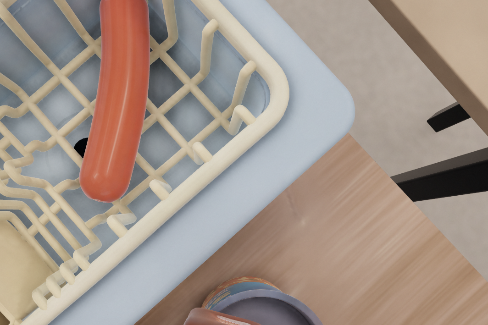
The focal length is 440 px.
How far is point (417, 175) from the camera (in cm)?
59.0
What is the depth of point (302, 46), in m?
0.206
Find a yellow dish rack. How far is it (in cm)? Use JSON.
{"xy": [11, 273], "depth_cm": 20.6}
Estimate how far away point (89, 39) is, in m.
0.251
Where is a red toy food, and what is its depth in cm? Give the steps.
Pixel: (129, 89)
Opposite edges: (97, 92), (147, 97)
Size in the image = √((147 − 97)² + (97 − 92)²) = 50 px
True size ≈ 2.6 cm
Depth = focal length × true size ÷ size in the image = 440 × 2.6 ÷ 50 = 22.9 cm
